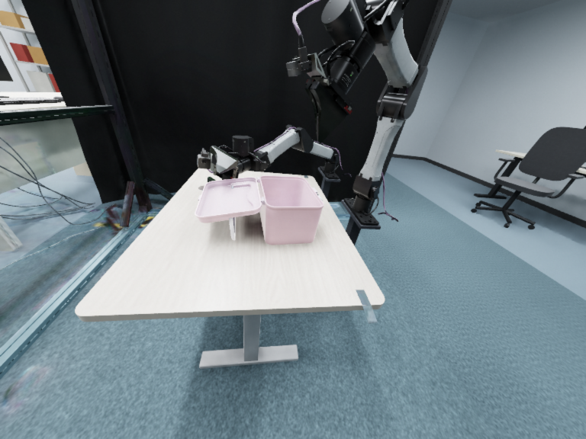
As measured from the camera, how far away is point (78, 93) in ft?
3.742

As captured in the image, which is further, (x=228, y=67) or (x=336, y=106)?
(x=228, y=67)

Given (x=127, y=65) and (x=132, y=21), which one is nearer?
(x=132, y=21)

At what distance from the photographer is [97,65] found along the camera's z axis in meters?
1.118

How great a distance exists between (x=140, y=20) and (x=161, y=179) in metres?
1.001

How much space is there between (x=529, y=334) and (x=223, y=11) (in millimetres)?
2584

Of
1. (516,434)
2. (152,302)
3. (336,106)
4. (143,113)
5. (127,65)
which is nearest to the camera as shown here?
(152,302)

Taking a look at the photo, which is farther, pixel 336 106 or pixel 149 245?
pixel 149 245

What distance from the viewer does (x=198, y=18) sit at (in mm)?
1116

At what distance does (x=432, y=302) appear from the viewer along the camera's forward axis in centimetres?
126.4

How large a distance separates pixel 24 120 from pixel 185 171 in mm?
828

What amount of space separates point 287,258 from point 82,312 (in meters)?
0.394

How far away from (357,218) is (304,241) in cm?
28.2

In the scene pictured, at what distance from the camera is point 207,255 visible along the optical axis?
1.588ft

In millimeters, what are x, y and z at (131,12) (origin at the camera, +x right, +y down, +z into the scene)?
(-904, -1160, 1089)

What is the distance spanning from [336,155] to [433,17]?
1209 millimetres

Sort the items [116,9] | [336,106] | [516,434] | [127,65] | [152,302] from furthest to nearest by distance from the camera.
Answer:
[127,65], [116,9], [516,434], [336,106], [152,302]

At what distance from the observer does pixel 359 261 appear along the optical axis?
21.11 inches

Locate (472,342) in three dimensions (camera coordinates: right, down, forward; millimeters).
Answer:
(984, 675, 1065)

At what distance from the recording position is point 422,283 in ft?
4.588

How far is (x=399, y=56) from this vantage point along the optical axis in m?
0.464

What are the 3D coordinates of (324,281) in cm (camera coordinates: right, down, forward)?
(7.5, 14.7, 46.1)

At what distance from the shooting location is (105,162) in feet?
4.522
